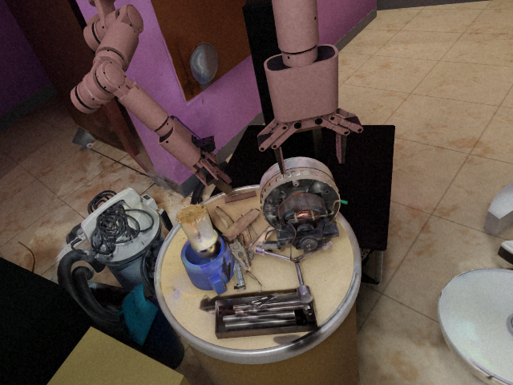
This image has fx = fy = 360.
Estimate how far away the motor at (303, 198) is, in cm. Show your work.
Physical span ~ 17.0 cm
Edges: (302, 157), (305, 250)
Span in the image = sqrt((305 - 302)**2 + (250 - 157)**2) = 93 px
Depth = focal length * physical span / span in the image = 360 * 17.0 / 93 = 65.8 cm
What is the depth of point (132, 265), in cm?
126.7
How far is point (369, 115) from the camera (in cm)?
193.7
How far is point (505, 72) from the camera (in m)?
1.923
